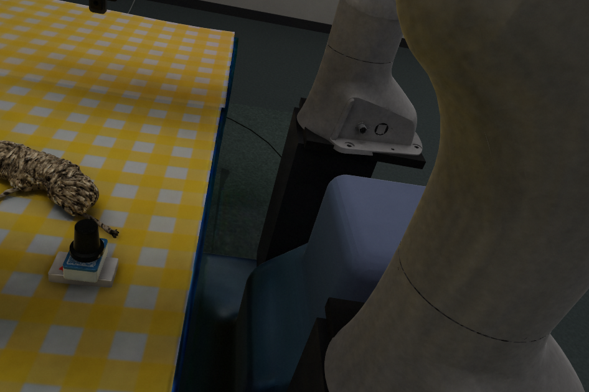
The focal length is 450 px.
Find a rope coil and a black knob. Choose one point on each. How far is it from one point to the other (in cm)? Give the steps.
Rope coil: pixel (2, 163), depth ≈ 52.8 cm
Black knob: pixel (81, 251), depth ≈ 41.6 cm
Gap in the image plane ≈ 15.9 cm
Depth gap = 52.8 - 41.6 = 11.2 cm
Straight-line distance = √(gap in the image plane² + depth gap²) = √(15.9² + 11.2²) = 19.4 cm
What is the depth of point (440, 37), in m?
0.189
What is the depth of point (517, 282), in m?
0.255
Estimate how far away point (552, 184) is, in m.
0.215
